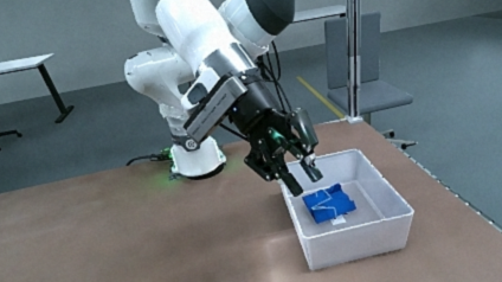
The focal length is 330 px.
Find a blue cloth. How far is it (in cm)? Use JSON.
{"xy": [339, 200], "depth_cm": 86.8}
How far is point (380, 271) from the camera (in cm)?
70.4
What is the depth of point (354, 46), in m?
1.230
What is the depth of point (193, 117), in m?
0.458
